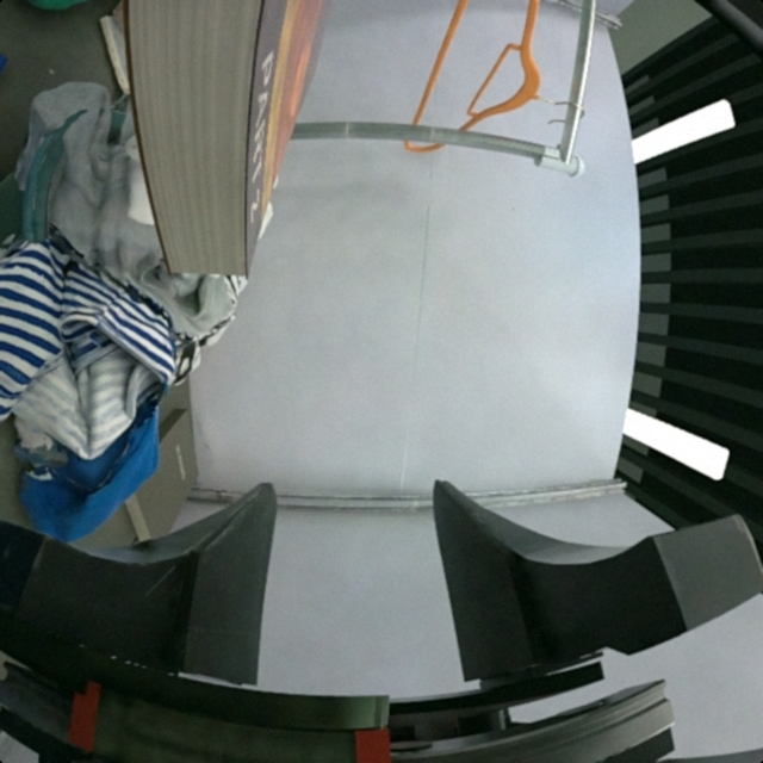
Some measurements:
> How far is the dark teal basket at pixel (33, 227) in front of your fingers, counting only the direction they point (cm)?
About 8.1 cm along the axis.
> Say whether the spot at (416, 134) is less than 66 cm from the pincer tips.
yes
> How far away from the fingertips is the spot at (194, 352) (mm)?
approx 260 mm
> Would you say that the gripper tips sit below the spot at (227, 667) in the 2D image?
No.
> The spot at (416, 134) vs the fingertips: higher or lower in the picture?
The spot at (416, 134) is higher in the picture.
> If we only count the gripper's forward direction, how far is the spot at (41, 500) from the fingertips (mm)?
14 mm more.
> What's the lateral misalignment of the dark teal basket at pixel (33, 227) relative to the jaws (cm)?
Looks like 18.0 cm left.
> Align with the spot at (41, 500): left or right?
Easy: left.
